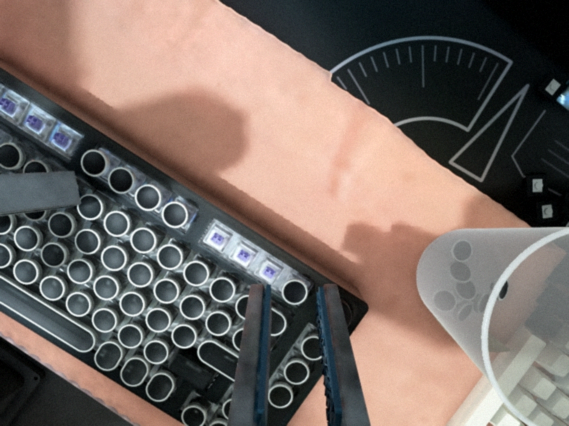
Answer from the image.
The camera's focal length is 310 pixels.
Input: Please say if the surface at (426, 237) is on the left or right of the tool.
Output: Should be right.
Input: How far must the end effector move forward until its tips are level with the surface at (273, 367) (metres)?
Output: Roughly 0.023 metres ahead of the tips.
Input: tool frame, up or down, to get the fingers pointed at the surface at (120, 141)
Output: It's up.
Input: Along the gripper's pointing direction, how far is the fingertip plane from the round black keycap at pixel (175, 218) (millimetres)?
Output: That'd be 60 millimetres.
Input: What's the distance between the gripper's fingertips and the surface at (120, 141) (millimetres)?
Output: 154 millimetres.
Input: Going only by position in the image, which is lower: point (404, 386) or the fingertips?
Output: Point (404, 386) is lower in the image.
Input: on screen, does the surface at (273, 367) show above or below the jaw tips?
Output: The surface at (273, 367) appears below the jaw tips in the frame.
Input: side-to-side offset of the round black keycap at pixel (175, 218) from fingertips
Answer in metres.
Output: 0.071 metres to the left.
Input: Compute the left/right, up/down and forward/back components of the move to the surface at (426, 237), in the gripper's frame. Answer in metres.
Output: It's 0.099 metres to the right, 0.023 metres down and 0.083 metres forward in the gripper's frame.
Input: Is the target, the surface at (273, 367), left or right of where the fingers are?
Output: Left, as far as I can tell.
